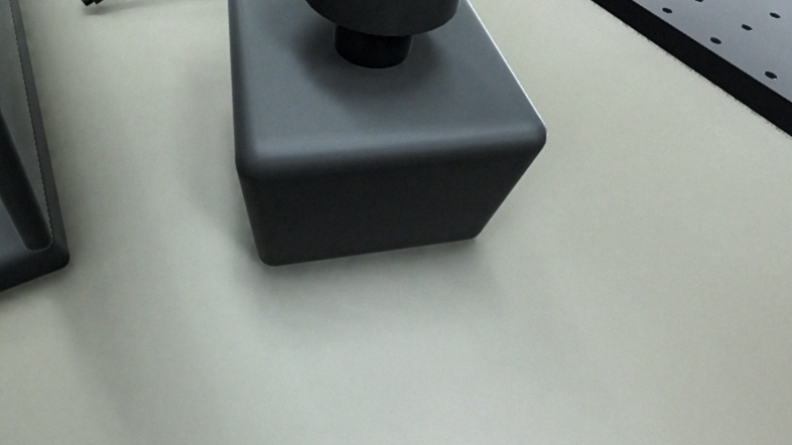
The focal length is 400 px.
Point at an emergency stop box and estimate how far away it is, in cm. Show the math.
Position in the image: (396, 65)
Endpoints: (231, 99), (505, 61)
Span in the image = √((505 − 231)² + (99 − 61)²) = 277 px
Actual span ≈ 7.6 cm
Depth = focal length × actual span ÷ span in the image = 400 × 7.6 ÷ 277 = 11.0 cm
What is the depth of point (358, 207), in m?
0.109
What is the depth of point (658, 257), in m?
0.149
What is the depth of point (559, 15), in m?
0.236
